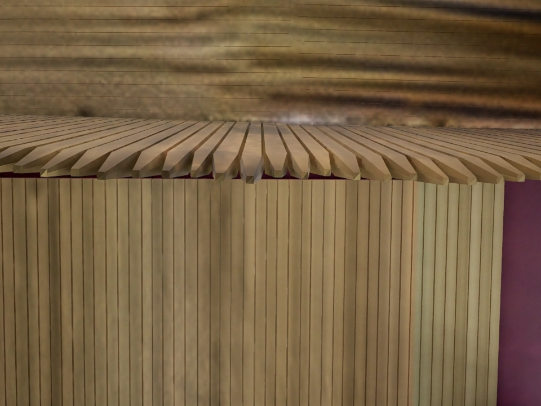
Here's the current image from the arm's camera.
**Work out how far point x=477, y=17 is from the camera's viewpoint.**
107 mm

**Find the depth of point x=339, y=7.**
106 mm

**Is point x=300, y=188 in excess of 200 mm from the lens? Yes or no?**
no

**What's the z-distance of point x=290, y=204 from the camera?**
110 mm

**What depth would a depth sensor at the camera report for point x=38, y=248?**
109 mm

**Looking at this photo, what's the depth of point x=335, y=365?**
112 mm

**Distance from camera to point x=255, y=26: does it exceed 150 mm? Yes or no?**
no

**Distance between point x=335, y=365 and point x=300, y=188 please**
25 mm

